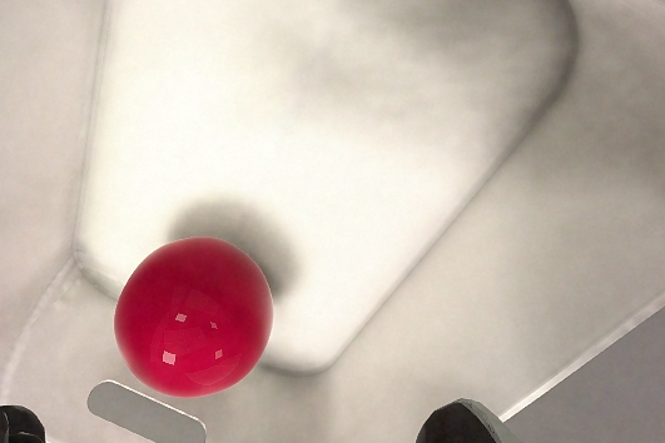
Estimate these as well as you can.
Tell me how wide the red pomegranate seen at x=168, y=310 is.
About 7.1 cm, judging by the image.
